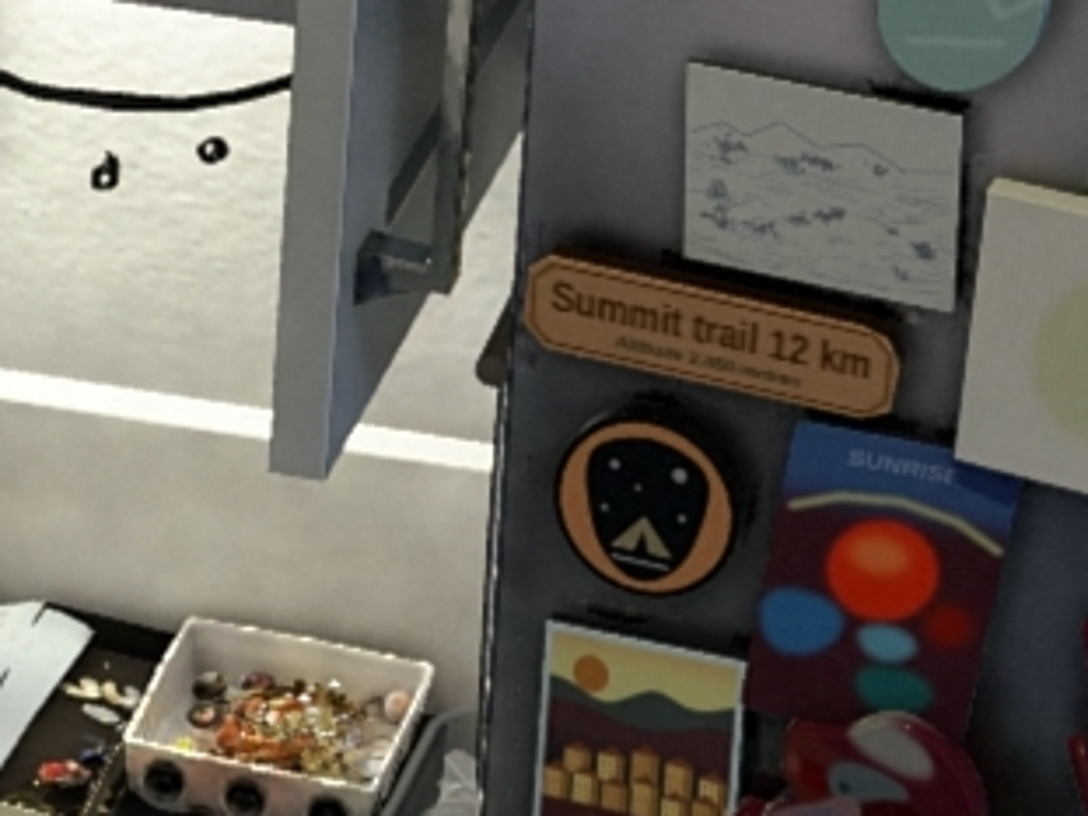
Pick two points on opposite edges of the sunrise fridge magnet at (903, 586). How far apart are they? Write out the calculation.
Actual size ≈ 6.8 cm
Edges: (769, 559), (994, 605)
Apparent size = √((994 - 769)² + (605 - 559)²) = 230 px
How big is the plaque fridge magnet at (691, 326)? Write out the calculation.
Actual size ≈ 11.3 cm
Edges: (528, 290), (902, 374)
Apparent size = √((902 - 528)² + (374 - 290)²) = 383 px
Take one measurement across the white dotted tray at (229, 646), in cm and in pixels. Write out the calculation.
Actual size ≈ 11.1 cm
Edges: (140, 704), (402, 758)
Apparent size = √((402 - 140)² + (758 - 704)²) = 268 px
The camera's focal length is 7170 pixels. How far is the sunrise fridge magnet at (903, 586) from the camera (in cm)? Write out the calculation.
Distance from the camera = focal length · actual size / apparent size = 7170 · 6.8 / 230 = 212.0 cm
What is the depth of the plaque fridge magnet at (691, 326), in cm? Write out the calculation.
Distance from the camera = focal length · actual size / apparent size = 7170 · 11.3 / 383 = 211.5 cm
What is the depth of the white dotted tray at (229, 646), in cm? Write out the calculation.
Distance from the camera = focal length · actual size / apparent size = 7170 · 11.1 / 268 = 297.0 cm
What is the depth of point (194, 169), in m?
2.96
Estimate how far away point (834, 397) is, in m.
2.08
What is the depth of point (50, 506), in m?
3.04
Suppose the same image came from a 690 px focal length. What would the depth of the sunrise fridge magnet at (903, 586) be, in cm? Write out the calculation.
Distance from the camera = focal length · actual size / apparent size = 690 · 6.8 / 230 = 20.4 cm
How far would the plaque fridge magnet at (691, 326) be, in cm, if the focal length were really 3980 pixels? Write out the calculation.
Distance from the camera = focal length · actual size / apparent size = 3980 · 11.3 / 383 = 117.4 cm
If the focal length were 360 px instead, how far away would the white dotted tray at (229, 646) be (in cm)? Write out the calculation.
Distance from the camera = focal length · actual size / apparent size = 360 · 11.1 / 268 = 14.9 cm
